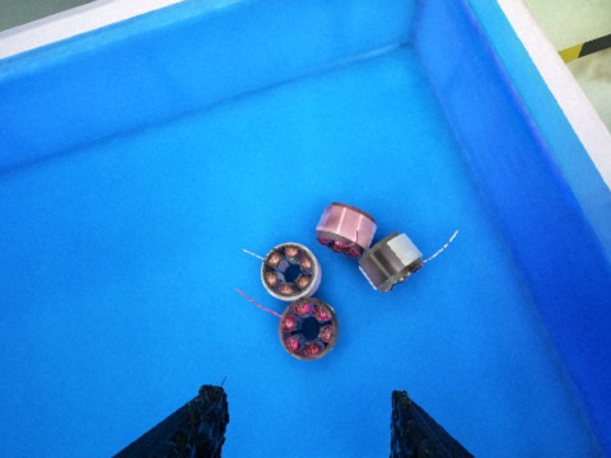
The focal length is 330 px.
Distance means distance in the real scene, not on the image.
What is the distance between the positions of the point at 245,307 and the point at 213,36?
185mm

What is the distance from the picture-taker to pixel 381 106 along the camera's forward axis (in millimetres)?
252

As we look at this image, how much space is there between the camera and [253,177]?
0.25 m

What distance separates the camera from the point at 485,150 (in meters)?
0.20

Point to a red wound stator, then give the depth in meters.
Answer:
(341, 237), 0.193 meters

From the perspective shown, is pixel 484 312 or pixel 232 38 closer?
pixel 484 312

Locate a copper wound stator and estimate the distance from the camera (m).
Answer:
[299,257], 0.211 m

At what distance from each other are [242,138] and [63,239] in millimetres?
158

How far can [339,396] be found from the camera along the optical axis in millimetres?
201

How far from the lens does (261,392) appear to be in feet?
0.69

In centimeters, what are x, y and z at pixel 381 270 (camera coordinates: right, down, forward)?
(4.4, 2.4, 18.4)

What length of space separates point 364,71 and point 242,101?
0.338 feet

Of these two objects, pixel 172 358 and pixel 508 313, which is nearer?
pixel 508 313

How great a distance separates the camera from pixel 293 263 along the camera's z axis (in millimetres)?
223

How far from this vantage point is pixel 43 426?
8.95 inches

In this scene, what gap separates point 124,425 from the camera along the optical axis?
0.22m

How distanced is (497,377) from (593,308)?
0.07m

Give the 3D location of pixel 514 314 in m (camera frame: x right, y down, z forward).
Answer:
(0.131, 0.053, 0.195)
